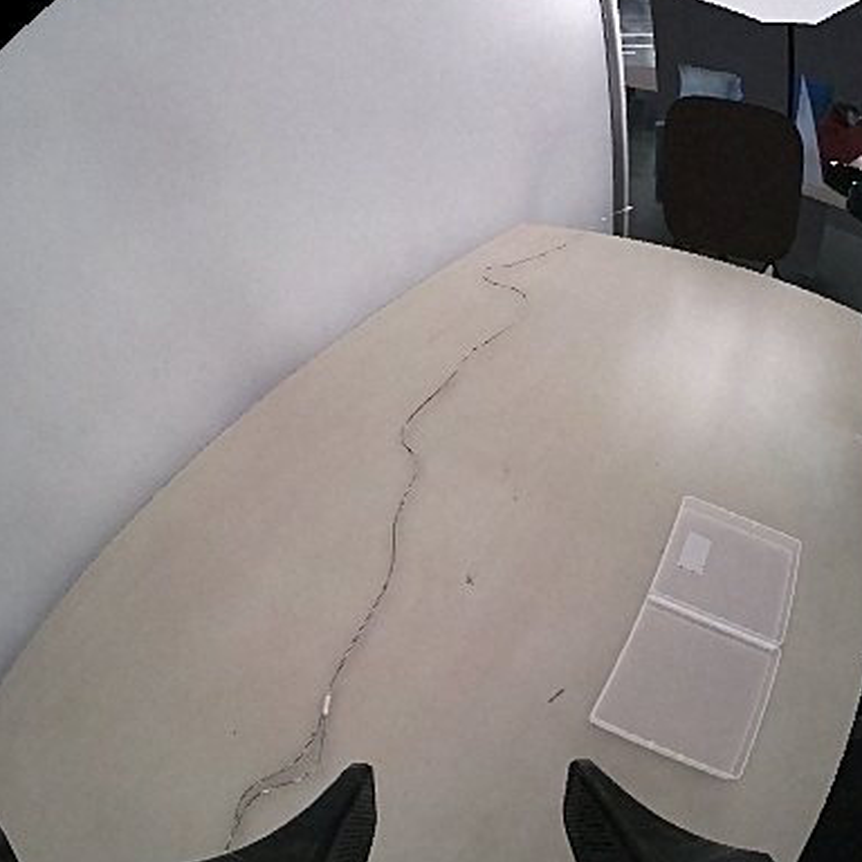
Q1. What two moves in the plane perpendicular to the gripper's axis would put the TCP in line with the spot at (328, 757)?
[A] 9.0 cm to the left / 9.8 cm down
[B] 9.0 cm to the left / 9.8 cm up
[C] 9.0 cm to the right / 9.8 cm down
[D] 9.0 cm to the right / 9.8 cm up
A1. A

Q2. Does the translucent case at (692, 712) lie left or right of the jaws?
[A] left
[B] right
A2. B

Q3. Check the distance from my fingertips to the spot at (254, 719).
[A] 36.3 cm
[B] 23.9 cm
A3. B

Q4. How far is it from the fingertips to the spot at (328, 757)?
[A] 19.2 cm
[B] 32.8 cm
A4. A

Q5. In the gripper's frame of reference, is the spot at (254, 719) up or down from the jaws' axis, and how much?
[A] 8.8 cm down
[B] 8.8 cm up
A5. A

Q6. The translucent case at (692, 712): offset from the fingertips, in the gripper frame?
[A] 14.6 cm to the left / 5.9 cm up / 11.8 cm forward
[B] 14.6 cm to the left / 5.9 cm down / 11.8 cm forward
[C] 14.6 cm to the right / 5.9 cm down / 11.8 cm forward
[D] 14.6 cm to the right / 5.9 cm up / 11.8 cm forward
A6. C

